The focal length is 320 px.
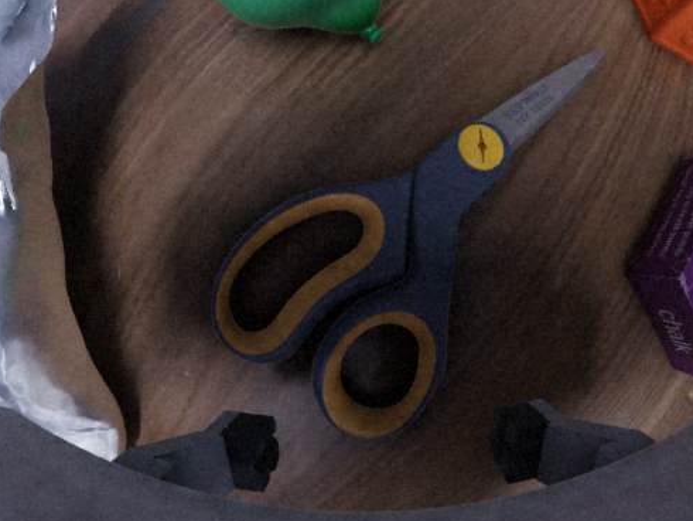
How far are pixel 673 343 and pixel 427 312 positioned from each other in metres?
0.12

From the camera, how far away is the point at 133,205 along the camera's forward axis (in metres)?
0.12

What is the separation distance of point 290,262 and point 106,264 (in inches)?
3.57

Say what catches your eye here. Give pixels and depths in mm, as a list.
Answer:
- orange block [652,34]: 88 mm

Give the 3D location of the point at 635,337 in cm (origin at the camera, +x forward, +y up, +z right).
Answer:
(10.0, -3.7, 12.9)

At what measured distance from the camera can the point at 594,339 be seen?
10.2 centimetres

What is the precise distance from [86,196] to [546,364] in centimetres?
21.8

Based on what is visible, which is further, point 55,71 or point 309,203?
point 55,71

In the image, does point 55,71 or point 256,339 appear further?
point 55,71

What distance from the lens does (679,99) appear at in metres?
0.09

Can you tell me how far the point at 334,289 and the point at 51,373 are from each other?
4.24 inches

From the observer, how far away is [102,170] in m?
0.12

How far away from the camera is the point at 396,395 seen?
10.9cm

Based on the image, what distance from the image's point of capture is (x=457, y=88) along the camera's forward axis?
0.11 meters

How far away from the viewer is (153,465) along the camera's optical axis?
49 mm

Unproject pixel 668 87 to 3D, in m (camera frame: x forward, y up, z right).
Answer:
(0.094, 0.094, 0.178)

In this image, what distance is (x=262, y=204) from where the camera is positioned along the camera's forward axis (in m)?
0.11

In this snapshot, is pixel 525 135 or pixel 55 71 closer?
pixel 525 135
